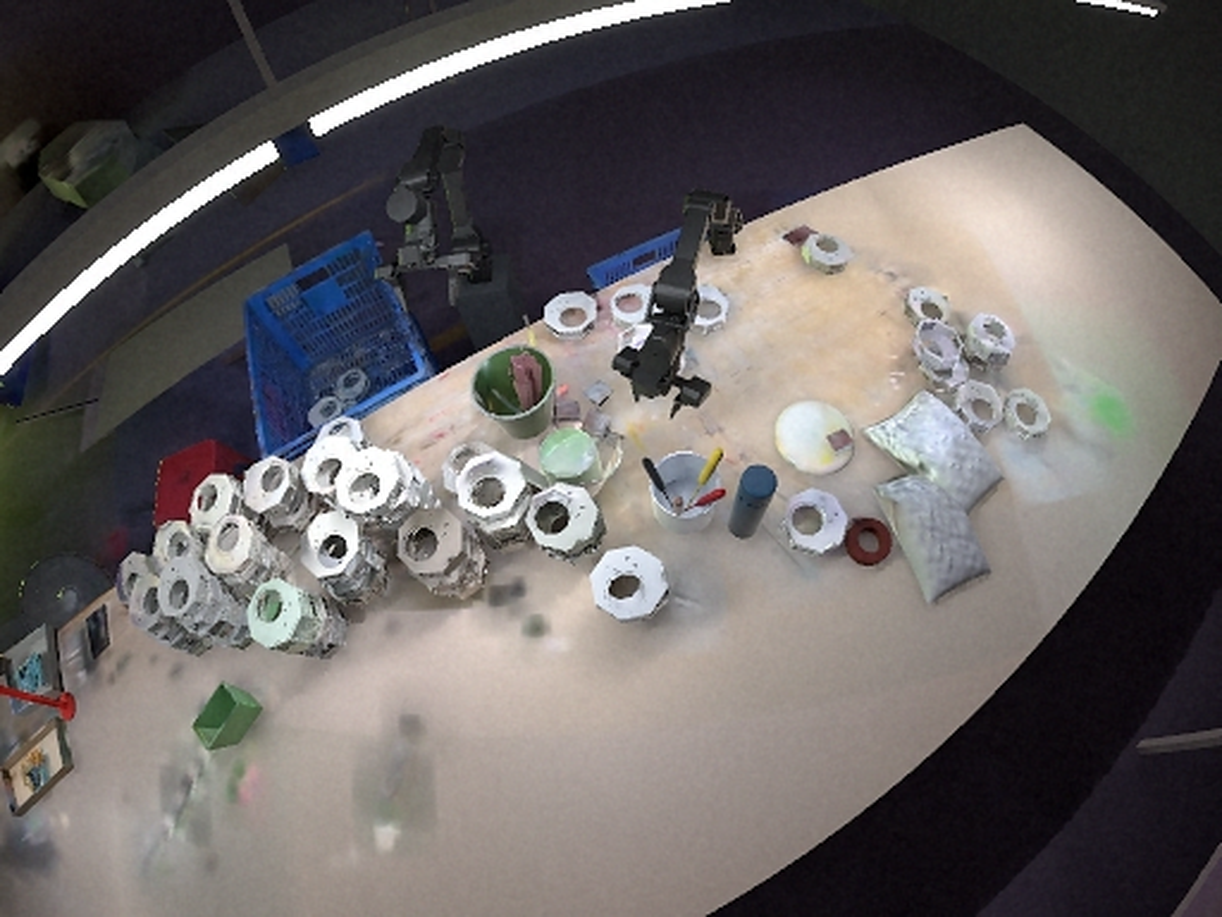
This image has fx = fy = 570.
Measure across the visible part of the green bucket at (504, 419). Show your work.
Actual span: about 18.2 cm
Edges: (483, 358), (553, 416)
Span in pixels = sqrt((553 - 483)^2 + (416 - 358)^2) = 91 px
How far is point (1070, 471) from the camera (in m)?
1.016
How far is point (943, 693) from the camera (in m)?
0.854
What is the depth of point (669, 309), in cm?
92.2
